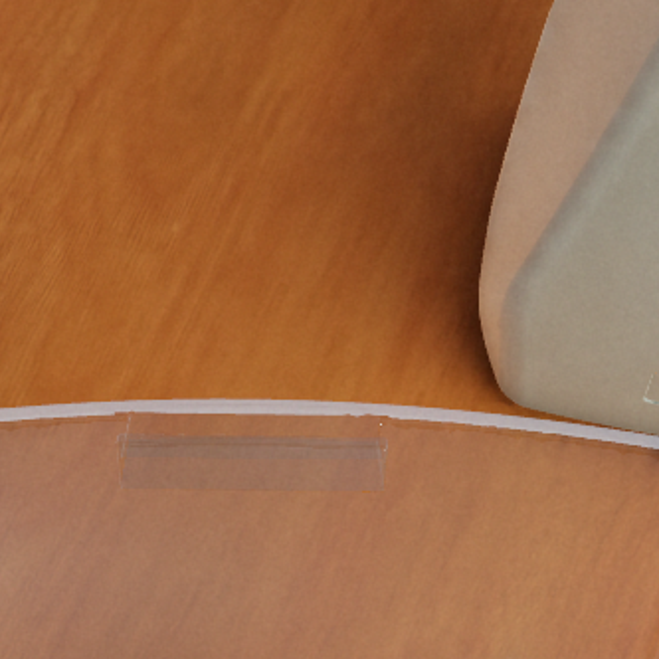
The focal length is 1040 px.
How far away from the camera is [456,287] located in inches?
10.72

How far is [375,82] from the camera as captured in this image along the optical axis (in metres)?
0.302

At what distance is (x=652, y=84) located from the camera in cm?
16.2

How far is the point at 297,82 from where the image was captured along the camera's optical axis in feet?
1.003

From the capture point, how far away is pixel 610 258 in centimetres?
19.6

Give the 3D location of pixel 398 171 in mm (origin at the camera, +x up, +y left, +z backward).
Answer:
(41, -18, -289)

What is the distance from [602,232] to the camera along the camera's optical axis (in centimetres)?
19.1

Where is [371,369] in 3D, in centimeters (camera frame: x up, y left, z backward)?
(-1.1, -1.0, -26.5)

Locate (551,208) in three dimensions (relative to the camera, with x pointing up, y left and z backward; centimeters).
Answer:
(2.1, -4.1, -19.9)

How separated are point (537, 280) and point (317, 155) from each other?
104 millimetres

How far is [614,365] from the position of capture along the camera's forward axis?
22.6 centimetres

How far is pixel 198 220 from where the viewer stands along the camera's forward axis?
0.953ft

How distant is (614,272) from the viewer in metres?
0.200
